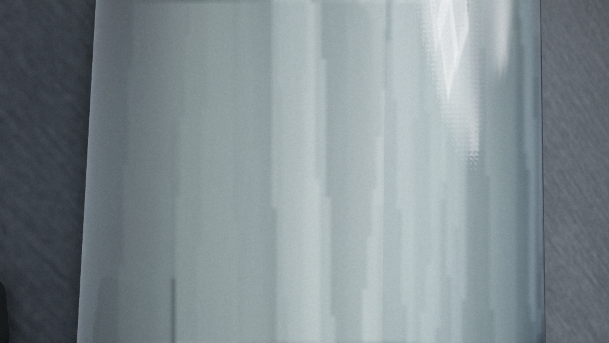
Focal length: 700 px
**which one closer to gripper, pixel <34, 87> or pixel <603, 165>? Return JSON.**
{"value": "pixel <34, 87>"}

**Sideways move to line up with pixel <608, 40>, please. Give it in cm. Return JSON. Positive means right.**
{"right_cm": 8.0}

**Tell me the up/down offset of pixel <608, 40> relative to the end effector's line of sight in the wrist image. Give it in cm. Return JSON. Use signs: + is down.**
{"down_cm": -3.4}

